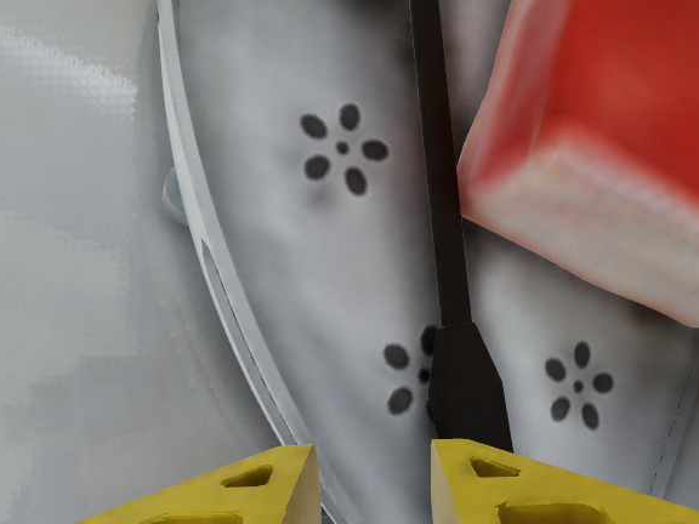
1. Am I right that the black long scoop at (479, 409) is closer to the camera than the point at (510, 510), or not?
no
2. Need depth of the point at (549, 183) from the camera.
Looks like 14 centimeters.
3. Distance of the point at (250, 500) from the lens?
About 7 centimeters.
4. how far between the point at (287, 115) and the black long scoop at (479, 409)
My estimate is 9 centimeters.
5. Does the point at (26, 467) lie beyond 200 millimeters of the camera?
no
